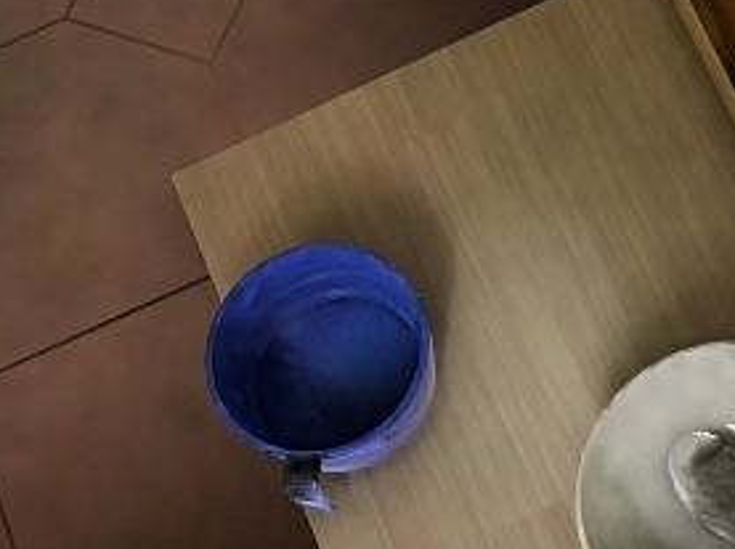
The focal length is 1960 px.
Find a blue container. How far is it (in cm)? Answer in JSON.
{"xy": [354, 377], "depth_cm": 96.7}
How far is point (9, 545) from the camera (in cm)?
196.4
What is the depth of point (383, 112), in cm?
101.7
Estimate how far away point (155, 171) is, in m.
2.080
